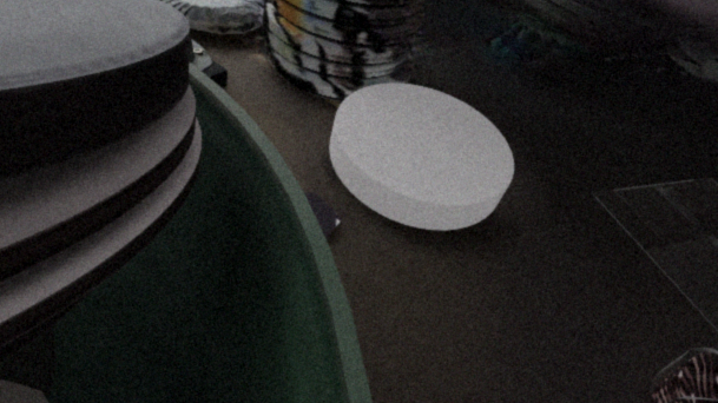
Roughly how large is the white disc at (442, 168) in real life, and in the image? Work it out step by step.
Physical size ≈ 20.4 cm
Edges: (336, 115), (501, 197)
Apparent size = sqrt((501 - 336)^2 + (197 - 115)^2) = 184 px
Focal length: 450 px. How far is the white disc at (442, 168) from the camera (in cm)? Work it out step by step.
Depth = focal length * physical size / apparent size = 450 * 20.4 / 184 = 49.9 cm
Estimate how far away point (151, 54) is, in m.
0.12
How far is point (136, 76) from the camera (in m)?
0.12
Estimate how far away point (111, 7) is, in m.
0.17
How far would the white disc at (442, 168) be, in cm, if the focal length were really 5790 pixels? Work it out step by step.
Depth = focal length * physical size / apparent size = 5790 * 20.4 / 184 = 641.9 cm
